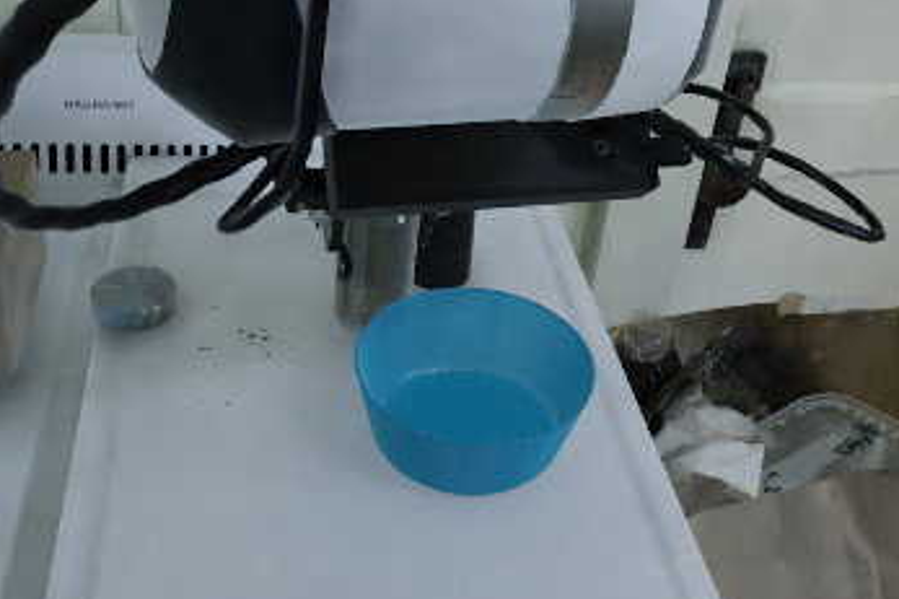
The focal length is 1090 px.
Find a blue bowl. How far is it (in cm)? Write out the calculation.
Pixel: (537, 390)
Endpoints: (360, 391), (592, 391)
Span in pixels = 592 - 360 = 232 px
Real span ~ 11.7 cm
Depth = focal length * real span / span in pixels = 1090 * 11.7 / 232 = 55.0 cm
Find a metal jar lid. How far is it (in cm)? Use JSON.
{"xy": [112, 296], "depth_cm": 59.8}
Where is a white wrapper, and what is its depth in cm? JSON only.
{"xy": [739, 468], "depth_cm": 82.2}
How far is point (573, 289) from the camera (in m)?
0.693
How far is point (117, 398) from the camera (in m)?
0.555
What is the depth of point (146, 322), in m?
0.595
